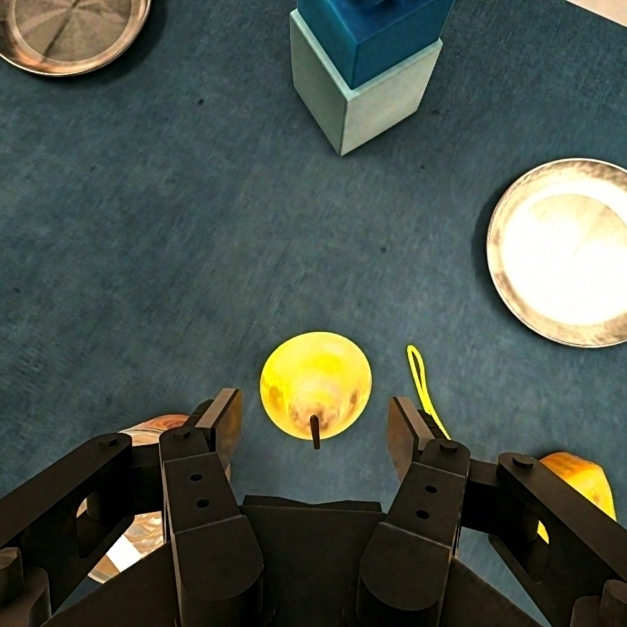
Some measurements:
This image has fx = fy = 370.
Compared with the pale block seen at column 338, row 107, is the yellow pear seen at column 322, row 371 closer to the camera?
yes
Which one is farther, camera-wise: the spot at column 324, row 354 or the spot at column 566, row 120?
spot at column 566, row 120
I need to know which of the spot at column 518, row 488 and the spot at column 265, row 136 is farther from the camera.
spot at column 265, row 136
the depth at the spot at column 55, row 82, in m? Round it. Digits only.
0.29
